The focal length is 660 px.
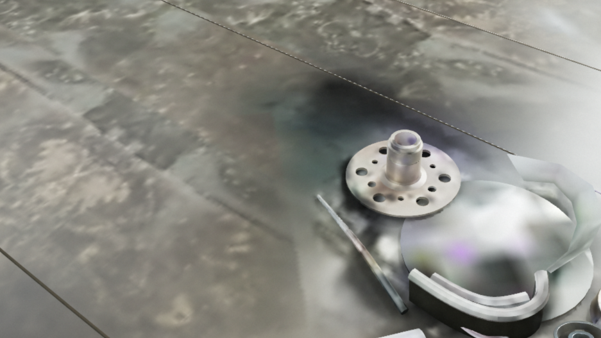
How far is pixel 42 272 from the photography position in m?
0.514

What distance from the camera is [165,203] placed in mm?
567

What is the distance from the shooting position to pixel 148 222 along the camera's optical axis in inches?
21.71

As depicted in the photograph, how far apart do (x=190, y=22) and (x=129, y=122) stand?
19.4cm

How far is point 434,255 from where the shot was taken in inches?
20.25

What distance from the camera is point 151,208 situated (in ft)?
1.849

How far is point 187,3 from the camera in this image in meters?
0.825

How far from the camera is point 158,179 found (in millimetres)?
590

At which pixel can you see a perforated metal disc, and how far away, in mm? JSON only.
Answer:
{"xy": [390, 181], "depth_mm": 571}

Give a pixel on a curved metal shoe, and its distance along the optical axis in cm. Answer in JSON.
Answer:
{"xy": [514, 322], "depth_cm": 44.4}

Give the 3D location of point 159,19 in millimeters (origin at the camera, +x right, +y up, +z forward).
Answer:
(-170, 180, 797)

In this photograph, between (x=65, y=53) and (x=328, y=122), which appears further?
(x=65, y=53)

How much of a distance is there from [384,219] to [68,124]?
1.072 feet

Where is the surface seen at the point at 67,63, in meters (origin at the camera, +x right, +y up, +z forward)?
(-0.257, 0.117, 0.731)

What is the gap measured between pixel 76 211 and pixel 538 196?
39.5 cm

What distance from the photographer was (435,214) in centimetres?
54.6

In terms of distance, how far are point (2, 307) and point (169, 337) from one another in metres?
0.131

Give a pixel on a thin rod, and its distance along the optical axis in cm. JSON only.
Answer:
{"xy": [392, 294], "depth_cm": 48.5}

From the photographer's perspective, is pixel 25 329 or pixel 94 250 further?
pixel 94 250
